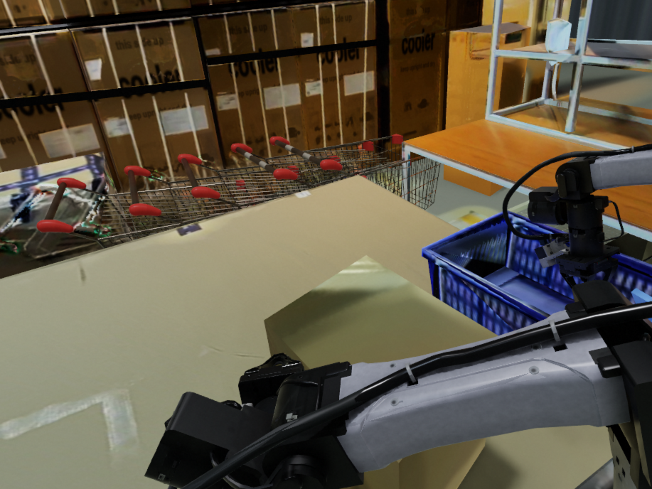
<question>I'd like to know the distance between point (355,283) and point (532,412). Give it in inches. Don't use digits.</question>
<answer>Eighteen inches.</answer>
<question>Which is the more distant of point (434,374) and point (355,283)?</question>
<answer>Point (355,283).</answer>
<question>camera to point (532,412) distance pls
Give it in inches. Don't use digits.</question>
<answer>Eleven inches.</answer>
<question>how far point (207,448) from point (347,359)
Give it in inches. Don't use digits.</question>
<answer>Eleven inches.</answer>
<question>Using depth, how far is point (454,431) from point (340,301)? Give it in inches. Don't use digits.</question>
<answer>Sixteen inches.</answer>
